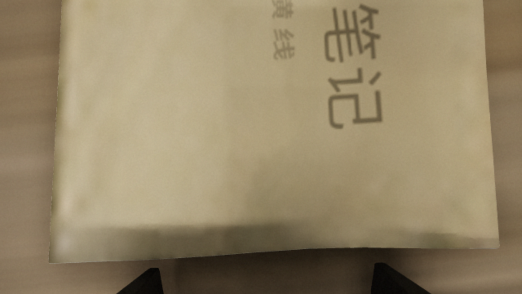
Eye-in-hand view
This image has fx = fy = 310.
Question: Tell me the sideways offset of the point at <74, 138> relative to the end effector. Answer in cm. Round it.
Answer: left by 6

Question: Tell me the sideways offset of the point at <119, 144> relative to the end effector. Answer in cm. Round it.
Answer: left by 5

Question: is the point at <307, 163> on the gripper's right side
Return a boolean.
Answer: true

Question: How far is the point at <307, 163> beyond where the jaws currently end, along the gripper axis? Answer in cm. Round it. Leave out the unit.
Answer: 1

